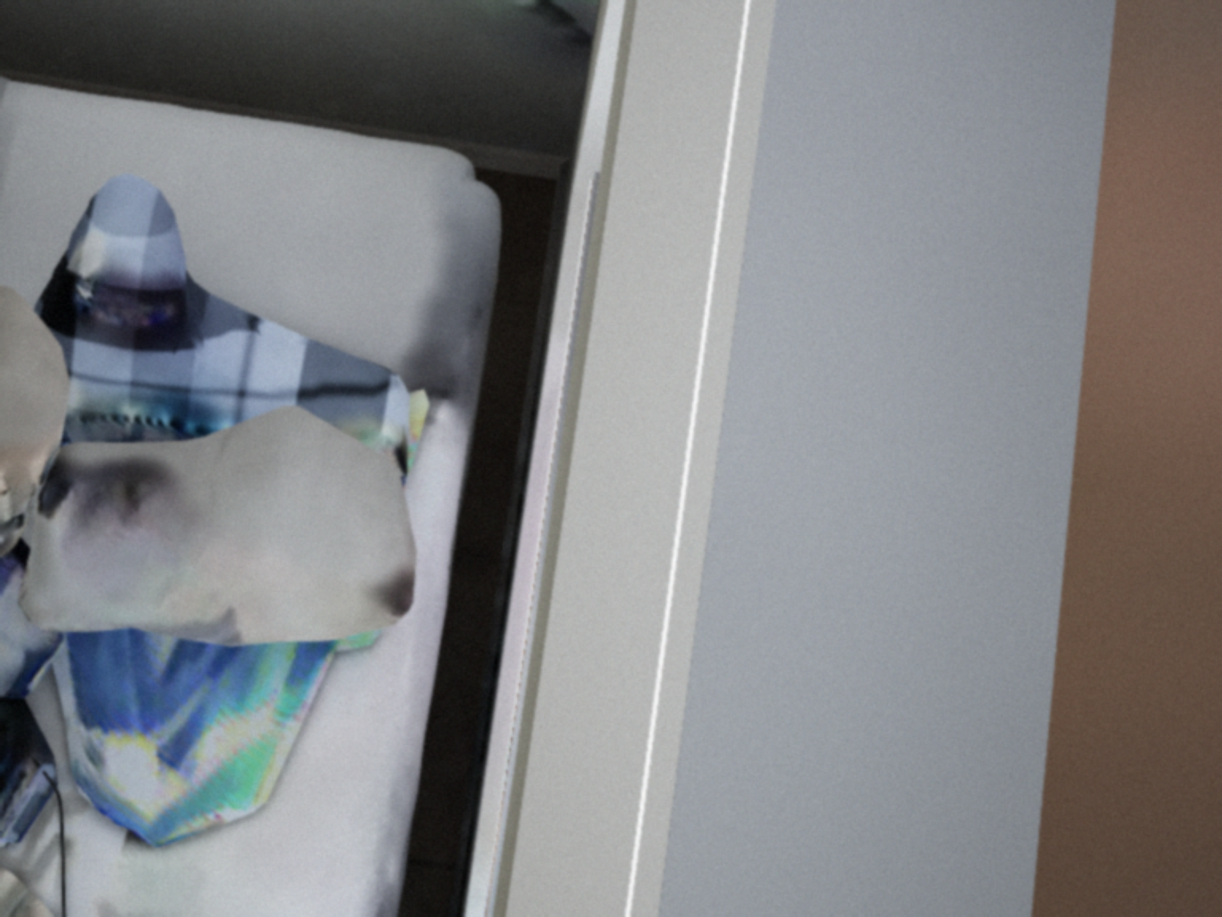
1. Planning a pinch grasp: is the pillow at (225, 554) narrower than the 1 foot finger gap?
Yep
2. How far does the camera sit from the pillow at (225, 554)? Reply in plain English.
The z-distance from the camera to the pillow at (225, 554) is 14 feet.
